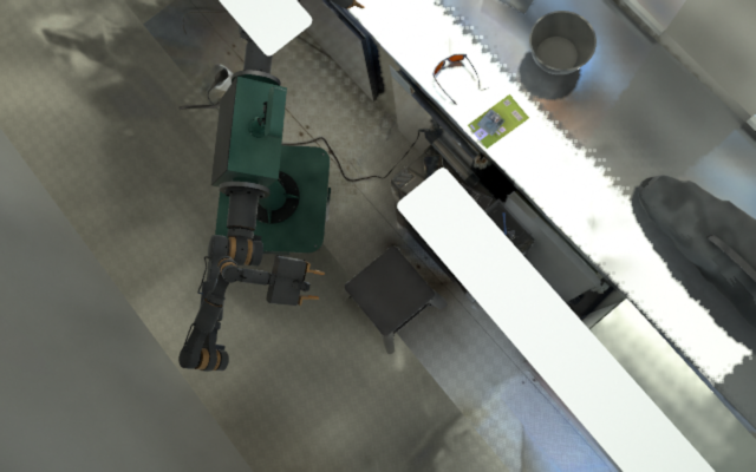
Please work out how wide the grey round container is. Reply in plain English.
The grey round container is roughly 23 cm across.
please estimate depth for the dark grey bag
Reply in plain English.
The range from the camera to the dark grey bag is 222 cm.
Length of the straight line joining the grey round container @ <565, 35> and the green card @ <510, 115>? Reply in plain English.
A straight line from the grey round container @ <565, 35> to the green card @ <510, 115> would be 36 cm long.
